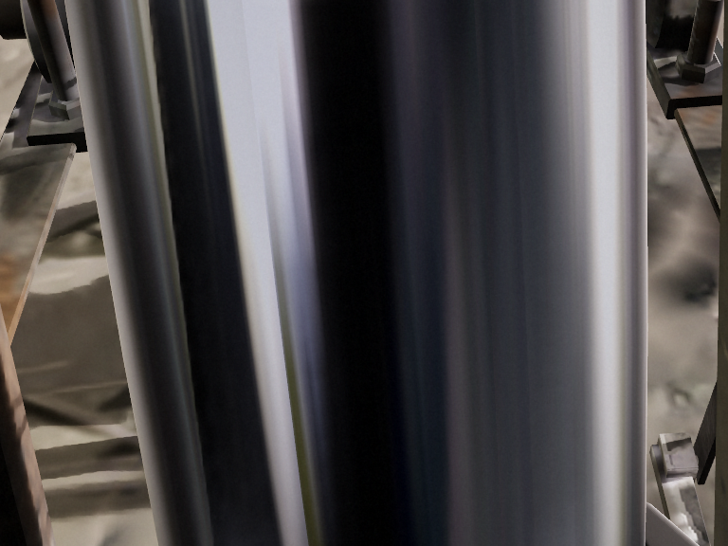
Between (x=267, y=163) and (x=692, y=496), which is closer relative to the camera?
(x=267, y=163)

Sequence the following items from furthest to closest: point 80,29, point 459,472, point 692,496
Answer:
1. point 692,496
2. point 459,472
3. point 80,29

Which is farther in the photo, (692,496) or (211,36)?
(692,496)

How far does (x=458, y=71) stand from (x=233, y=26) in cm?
1.8

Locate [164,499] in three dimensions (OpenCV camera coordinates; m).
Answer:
(-0.016, 0.018, 0.088)

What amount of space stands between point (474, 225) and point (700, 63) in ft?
0.934

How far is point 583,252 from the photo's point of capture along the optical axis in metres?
0.083

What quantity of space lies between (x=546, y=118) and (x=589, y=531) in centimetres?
3.5

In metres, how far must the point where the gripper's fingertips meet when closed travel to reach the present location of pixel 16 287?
0.219

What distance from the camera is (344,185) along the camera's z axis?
88mm

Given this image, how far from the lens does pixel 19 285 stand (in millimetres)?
308

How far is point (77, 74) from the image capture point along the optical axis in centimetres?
7.7

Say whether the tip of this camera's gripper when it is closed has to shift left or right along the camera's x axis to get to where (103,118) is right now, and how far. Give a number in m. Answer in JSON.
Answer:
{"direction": "left", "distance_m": 0.023}

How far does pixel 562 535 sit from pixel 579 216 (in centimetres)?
3.1

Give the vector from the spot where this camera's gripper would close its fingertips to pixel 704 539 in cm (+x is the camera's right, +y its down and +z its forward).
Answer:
(21.1, 13.8, 57.8)

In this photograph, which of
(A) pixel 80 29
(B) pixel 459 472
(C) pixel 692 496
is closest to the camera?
(A) pixel 80 29

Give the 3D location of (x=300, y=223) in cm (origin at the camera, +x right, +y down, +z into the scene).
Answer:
(-0.5, -0.4, 8.9)

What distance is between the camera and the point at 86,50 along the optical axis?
0.250 feet

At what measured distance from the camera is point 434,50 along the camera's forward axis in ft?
0.277

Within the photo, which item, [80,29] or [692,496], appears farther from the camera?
[692,496]

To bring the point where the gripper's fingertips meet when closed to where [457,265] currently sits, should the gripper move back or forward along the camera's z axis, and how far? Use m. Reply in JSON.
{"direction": "back", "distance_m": 0.024}

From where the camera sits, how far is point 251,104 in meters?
0.089

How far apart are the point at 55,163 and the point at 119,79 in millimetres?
283

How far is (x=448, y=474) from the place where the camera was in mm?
97

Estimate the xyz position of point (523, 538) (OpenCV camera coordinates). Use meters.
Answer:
(0.015, 0.025, 0.103)

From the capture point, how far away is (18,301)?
30.3cm

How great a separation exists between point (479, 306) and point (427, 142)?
0.57 inches
